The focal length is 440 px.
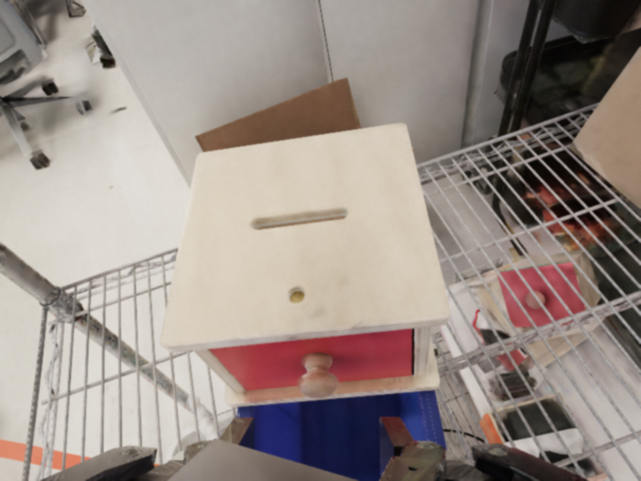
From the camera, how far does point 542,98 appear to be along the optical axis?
1.020 m

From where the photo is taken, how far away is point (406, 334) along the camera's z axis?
24.3 centimetres

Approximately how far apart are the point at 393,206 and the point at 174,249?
16.18 inches

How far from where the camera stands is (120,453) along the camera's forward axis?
11.6 cm

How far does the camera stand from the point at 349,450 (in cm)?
40.5

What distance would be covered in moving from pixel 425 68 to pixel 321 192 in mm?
1106

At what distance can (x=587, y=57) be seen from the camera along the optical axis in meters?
1.075

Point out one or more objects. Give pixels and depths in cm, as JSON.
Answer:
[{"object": "wooden box", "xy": [296, 265], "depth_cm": 24.3}]

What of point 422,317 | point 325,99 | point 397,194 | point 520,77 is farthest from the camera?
point 325,99

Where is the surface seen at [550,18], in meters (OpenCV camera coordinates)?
(0.444, -0.428, 0.844)

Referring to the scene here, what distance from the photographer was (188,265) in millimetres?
255

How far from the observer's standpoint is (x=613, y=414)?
2.498ft

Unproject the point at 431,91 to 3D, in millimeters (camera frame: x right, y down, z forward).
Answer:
(332, -444, 1302)

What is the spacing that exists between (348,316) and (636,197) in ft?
1.539

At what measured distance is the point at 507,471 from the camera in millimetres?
107

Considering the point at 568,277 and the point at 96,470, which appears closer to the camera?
the point at 96,470

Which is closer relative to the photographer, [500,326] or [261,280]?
[261,280]

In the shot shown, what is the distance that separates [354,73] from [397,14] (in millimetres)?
175
